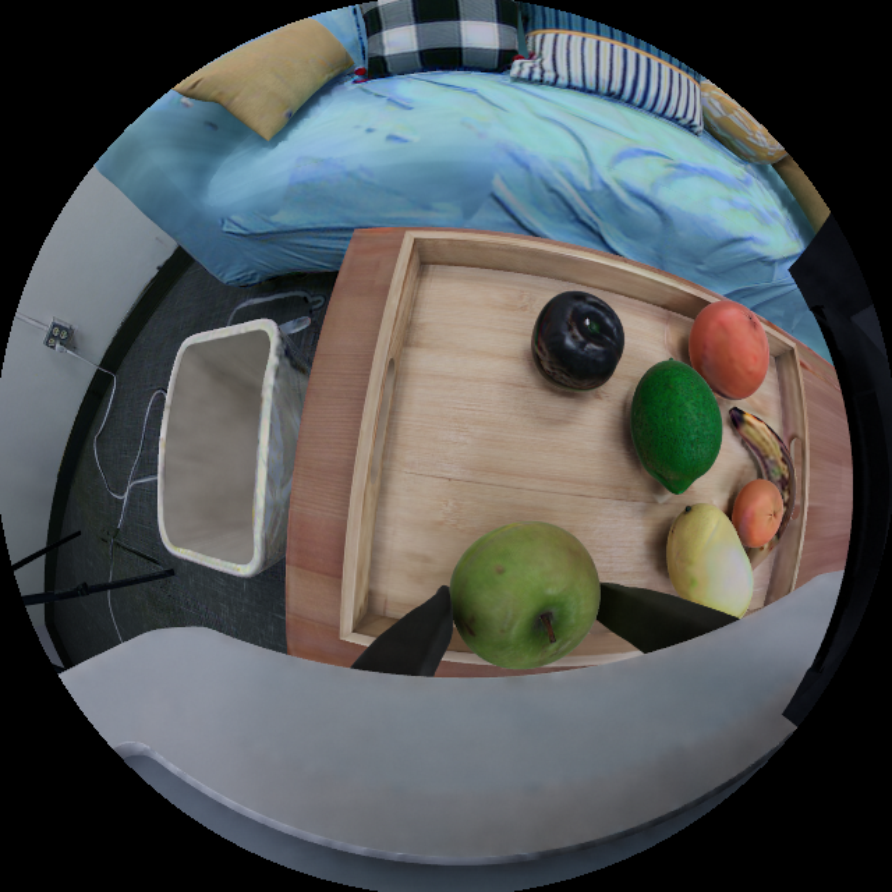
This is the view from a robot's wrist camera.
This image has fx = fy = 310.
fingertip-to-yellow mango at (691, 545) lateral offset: right: 12 cm
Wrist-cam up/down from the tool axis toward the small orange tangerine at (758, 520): up
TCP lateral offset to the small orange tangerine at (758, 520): right: 21 cm
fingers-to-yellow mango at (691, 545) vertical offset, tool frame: up: 1 cm
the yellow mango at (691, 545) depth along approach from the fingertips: 1 cm
